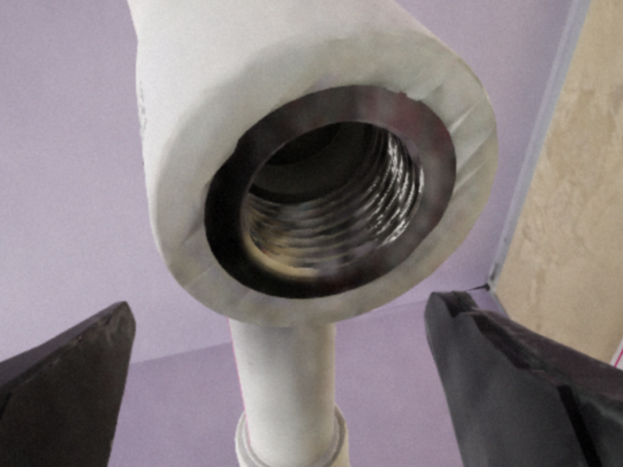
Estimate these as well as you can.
Seen from the camera, of the spot at pixel (573, 463) and the spot at pixel (147, 329) the further one is the spot at pixel (147, 329).
Comparing how far the spot at pixel (300, 178) and the spot at pixel (77, 431) are from the camera, the farther is the spot at pixel (77, 431).
The real-world distance between the spot at pixel (392, 412) and the spot at pixel (300, 178) is approximately 0.762 m.
The estimated distance from the spot at pixel (147, 329) to the spot at pixel (580, 218) is 0.577 m.
As the crow flies, the spot at pixel (537, 463) to the spot at pixel (77, 431) is 0.088 m.
